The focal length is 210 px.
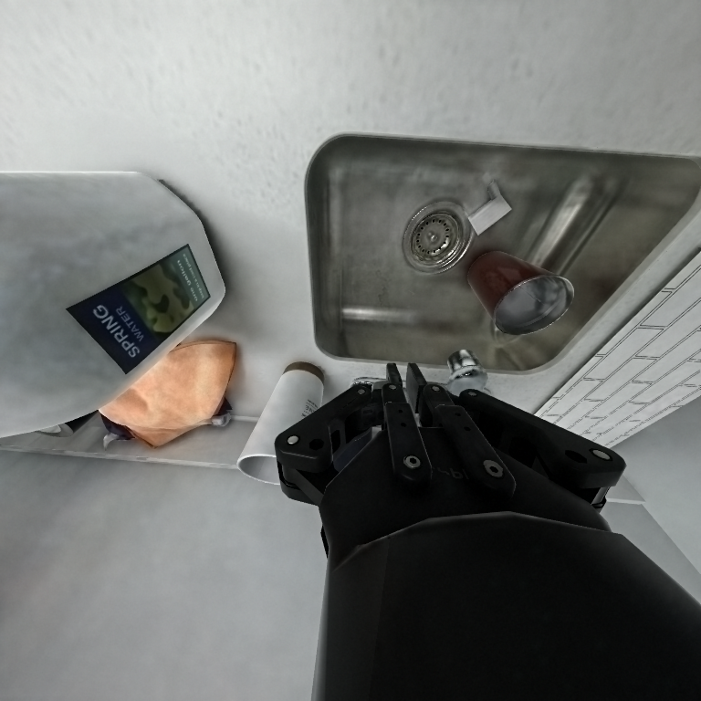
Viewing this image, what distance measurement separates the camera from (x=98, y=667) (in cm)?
24.6

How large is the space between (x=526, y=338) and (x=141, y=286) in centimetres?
54.9

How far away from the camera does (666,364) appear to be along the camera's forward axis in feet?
1.012

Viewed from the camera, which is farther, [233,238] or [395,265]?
[395,265]

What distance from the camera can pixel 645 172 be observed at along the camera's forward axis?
23.9 centimetres

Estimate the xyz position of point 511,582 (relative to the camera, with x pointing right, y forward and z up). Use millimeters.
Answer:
(22, 28, -31)

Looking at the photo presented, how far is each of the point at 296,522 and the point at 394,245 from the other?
50.8cm

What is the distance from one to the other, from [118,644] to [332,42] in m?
0.652

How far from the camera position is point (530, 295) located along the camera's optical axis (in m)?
0.330

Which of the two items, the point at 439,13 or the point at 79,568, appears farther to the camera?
the point at 79,568

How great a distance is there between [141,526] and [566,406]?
753 mm

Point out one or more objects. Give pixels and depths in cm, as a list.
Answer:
- reddish tumbler [525, 309]: 32.9 cm
- sink drain strainer [435, 234]: 38.6 cm
- small white block [498, 207]: 32.2 cm

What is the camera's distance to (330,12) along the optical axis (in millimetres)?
145

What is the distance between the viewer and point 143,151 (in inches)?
7.76

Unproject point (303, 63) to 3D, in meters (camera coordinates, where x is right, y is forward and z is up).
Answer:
(-0.035, 0.159, 0.217)

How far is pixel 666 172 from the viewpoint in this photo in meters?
0.221

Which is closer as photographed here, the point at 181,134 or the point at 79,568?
the point at 181,134

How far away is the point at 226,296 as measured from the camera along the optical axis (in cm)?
28.8
